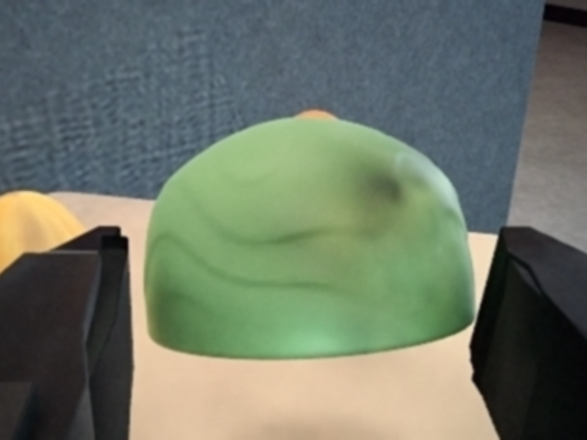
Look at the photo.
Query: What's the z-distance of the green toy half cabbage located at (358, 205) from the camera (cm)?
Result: ~9.2 centimeters
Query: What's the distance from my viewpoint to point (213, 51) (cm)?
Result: ~31.0 centimeters
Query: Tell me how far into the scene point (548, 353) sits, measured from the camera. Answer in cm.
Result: ~8.0 centimeters
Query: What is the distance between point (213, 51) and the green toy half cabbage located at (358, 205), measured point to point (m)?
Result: ~0.233 meters
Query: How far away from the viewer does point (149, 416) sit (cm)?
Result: ~13.8 centimeters
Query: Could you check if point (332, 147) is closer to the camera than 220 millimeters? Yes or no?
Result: yes
